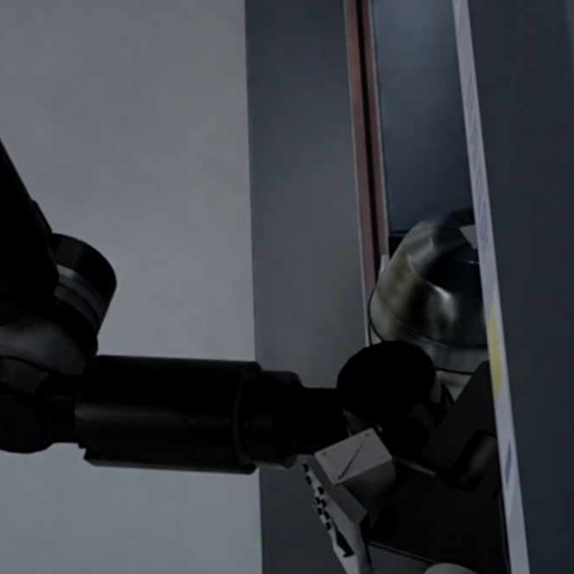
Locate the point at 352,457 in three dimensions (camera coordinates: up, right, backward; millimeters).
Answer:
(-78, 30, -1373)

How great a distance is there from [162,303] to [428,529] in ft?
6.703

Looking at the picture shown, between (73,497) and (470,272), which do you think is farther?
(73,497)

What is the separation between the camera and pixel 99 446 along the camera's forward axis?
1909 mm

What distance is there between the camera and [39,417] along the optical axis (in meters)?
1.946

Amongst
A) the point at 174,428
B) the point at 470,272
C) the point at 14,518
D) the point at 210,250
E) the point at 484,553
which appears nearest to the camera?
the point at 484,553

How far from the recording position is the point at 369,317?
2.094 metres

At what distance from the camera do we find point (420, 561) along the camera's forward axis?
1339 mm

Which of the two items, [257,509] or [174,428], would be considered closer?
[174,428]

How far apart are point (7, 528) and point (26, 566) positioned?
0.185 feet

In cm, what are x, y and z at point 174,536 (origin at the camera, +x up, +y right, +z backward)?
(-26.0, -11.7, -314.6)

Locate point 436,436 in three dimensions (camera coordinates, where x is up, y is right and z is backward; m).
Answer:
(-0.069, 0.069, -1.388)

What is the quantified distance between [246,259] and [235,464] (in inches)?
60.84

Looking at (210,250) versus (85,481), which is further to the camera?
(210,250)

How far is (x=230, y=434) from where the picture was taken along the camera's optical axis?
1.874 meters

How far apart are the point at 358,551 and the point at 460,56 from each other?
23.1 cm

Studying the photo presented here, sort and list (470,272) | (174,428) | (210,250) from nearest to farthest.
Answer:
(174,428) < (470,272) < (210,250)

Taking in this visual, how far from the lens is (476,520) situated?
134.7 cm

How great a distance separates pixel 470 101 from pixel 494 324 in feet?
0.422

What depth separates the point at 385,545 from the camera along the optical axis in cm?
134.5

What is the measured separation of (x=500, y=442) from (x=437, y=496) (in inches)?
8.51

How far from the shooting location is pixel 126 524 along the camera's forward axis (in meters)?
3.158

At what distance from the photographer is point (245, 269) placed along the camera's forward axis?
3.414 metres
